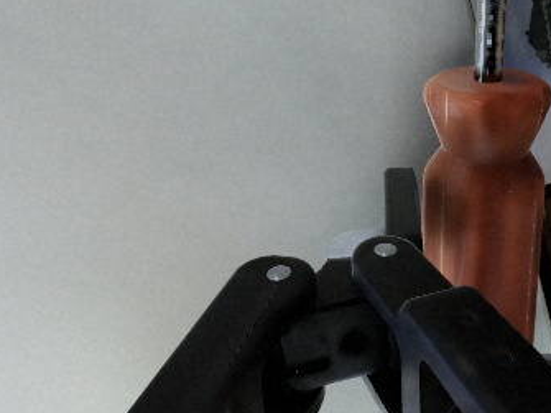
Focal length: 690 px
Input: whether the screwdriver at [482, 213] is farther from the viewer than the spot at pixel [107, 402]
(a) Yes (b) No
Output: (b)
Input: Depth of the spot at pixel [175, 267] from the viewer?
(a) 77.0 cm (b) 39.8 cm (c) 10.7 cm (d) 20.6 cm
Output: (d)
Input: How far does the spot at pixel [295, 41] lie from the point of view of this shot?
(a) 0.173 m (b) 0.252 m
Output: (a)
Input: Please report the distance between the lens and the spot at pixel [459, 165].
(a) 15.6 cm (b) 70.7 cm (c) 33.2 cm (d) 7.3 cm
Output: (a)
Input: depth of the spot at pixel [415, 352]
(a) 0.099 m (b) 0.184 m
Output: (a)
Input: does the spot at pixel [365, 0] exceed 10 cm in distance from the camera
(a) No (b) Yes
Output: (b)
